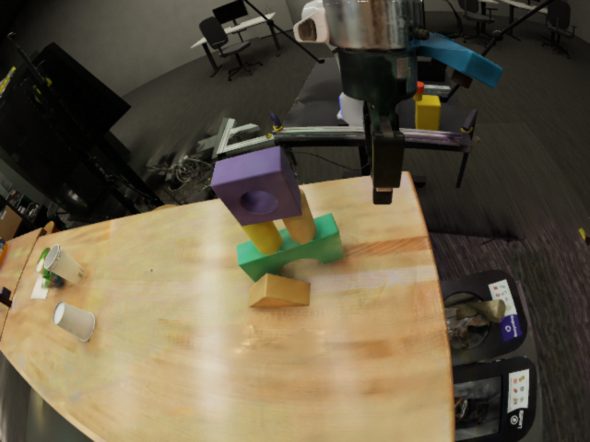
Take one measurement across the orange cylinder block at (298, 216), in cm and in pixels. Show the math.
Real size ≈ 3.8 cm
Edge pixels: (283, 222), (311, 212)
Size in the image = sqrt((311 - 283)^2 + (222 - 212)^2) = 30 px
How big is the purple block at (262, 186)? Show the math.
Real size ≈ 8.1 cm
Edge pixels: (219, 197), (294, 179)
Size in the image = sqrt((294 - 219)^2 + (197 - 179)^2) = 77 px
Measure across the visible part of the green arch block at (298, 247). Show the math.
Real size ≈ 15.0 cm
Edge pixels: (240, 267), (339, 234)
Size in the image = sqrt((339 - 240)^2 + (267 - 234)^2) = 104 px
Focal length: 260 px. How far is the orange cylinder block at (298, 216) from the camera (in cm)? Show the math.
Distance from the camera = focal length * real size / size in the image = 260 * 3.8 / 30 = 32.9 cm
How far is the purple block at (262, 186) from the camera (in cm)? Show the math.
Distance from the camera = focal length * real size / size in the image = 260 * 8.1 / 77 = 27.4 cm
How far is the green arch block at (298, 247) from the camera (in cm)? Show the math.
Distance from the camera = focal length * real size / size in the image = 260 * 15.0 / 104 = 37.5 cm
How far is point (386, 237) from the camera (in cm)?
41.4
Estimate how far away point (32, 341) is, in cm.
47.9
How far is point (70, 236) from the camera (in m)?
0.726
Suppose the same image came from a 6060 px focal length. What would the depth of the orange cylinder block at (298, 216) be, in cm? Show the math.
Distance from the camera = focal length * real size / size in the image = 6060 * 3.8 / 30 = 767.6 cm
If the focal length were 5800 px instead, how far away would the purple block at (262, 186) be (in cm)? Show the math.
Distance from the camera = focal length * real size / size in the image = 5800 * 8.1 / 77 = 610.1 cm
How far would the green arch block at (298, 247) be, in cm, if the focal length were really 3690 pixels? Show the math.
Distance from the camera = focal length * real size / size in the image = 3690 * 15.0 / 104 = 532.2 cm
